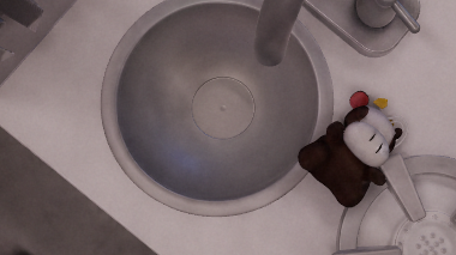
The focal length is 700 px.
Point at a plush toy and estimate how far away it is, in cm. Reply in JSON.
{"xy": [340, 171], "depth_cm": 47.7}
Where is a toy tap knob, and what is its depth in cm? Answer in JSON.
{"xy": [379, 0], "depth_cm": 45.2}
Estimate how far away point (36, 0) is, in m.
0.451
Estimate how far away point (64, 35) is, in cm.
50.1
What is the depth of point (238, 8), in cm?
52.0
